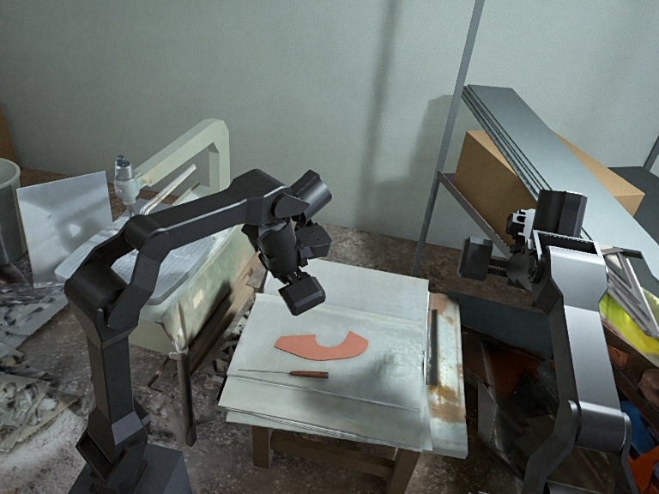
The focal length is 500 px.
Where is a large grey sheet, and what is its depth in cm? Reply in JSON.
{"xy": [362, 411], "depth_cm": 87.0}
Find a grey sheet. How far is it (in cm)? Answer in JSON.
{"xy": [384, 358], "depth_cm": 95.3}
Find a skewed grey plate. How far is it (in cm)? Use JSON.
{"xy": [254, 419], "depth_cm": 84.7}
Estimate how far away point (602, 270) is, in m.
0.534
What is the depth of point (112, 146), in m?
2.163
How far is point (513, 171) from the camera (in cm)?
108.0
